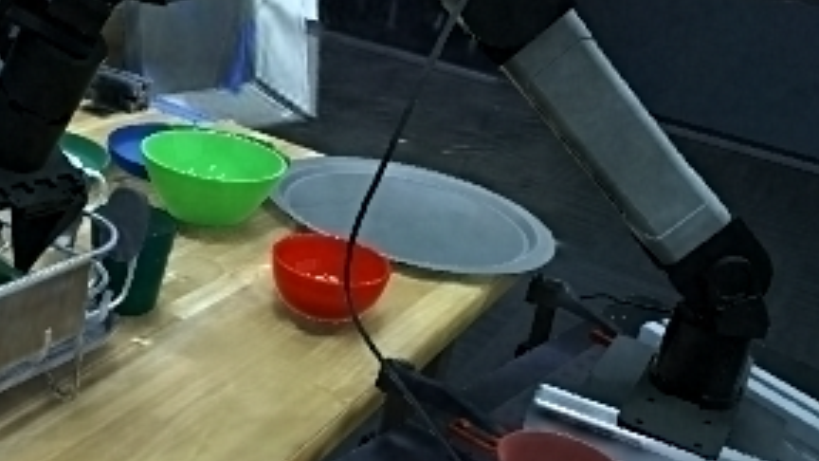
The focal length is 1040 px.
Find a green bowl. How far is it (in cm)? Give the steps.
Pixel: (211, 192)
Opposite edges: (151, 179), (277, 179)
Apparent size = 277 - 151 = 126 px
Physical size ~ 13.2 cm
Distance from the camera = focal length * physical size / apparent size = 1040 * 13.2 / 126 = 109.0 cm
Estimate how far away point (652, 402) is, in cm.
76.3
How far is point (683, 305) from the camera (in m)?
0.783
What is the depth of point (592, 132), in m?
0.699
